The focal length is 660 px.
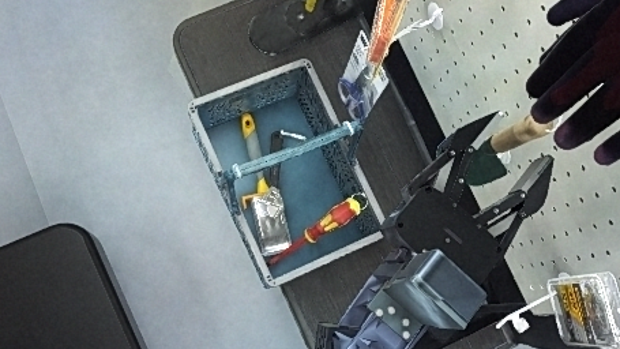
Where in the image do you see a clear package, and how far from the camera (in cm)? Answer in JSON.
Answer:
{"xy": [590, 306], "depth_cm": 53.3}

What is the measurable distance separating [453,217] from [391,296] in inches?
3.33

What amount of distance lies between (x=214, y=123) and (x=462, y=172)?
2.197 feet

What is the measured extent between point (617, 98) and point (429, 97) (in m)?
0.533

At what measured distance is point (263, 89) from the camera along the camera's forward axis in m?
1.055

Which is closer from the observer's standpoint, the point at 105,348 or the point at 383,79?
the point at 383,79

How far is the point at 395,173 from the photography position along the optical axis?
115.7cm

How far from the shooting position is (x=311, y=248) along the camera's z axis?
1.108m

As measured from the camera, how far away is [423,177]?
0.510 metres

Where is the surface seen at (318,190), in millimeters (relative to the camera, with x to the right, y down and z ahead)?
(14, 27, 1130)

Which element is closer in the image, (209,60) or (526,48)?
(526,48)

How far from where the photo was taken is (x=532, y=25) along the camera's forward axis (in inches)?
23.86

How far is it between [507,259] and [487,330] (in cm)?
29.9

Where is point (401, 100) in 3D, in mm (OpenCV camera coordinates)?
(165, -134, 1187)

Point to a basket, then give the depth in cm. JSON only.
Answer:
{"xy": [305, 192], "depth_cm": 112.7}

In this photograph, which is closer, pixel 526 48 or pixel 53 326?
pixel 526 48

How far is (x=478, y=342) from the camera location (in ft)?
3.642

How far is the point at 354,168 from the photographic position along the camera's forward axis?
0.993 m

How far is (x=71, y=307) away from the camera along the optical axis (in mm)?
1533
